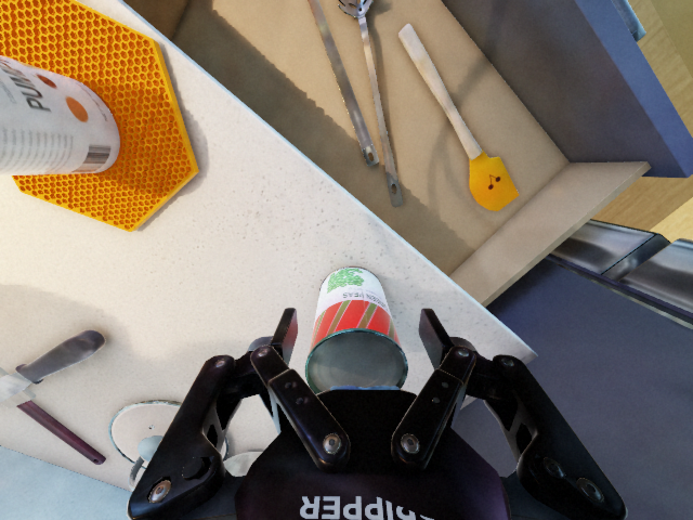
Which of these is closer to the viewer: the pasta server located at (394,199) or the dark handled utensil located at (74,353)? the dark handled utensil
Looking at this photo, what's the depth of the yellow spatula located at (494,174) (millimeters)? approx. 402 mm
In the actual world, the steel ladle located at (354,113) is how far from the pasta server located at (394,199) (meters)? approx. 0.152 m
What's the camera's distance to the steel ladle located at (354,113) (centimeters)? approx. 37.0 cm
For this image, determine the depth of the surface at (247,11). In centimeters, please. approx. 32.7 cm
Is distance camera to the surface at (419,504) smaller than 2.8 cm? no
